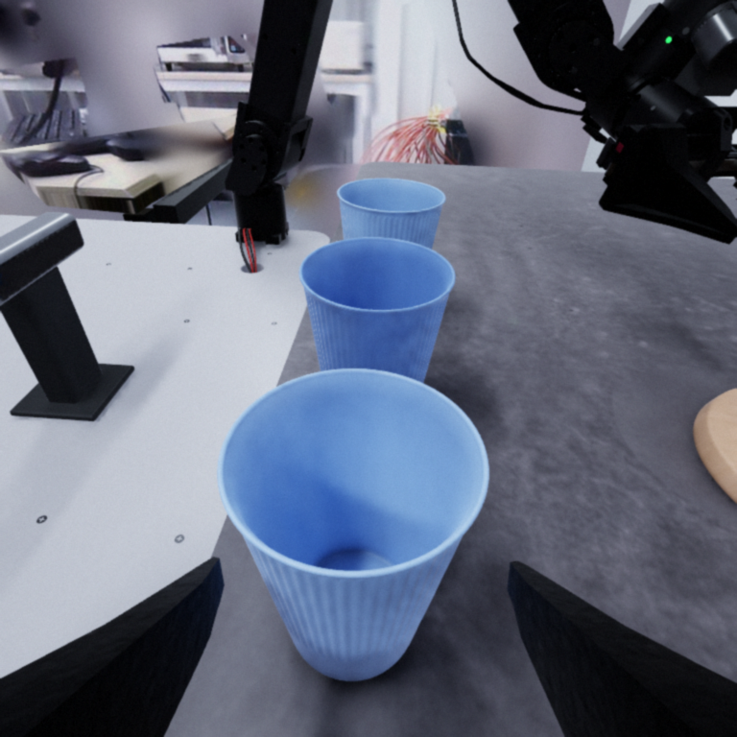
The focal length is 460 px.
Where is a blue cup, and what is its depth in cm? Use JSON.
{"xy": [394, 318], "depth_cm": 22.4}
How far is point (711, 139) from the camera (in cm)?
32.9
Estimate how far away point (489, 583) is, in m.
0.226
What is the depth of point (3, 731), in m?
0.070
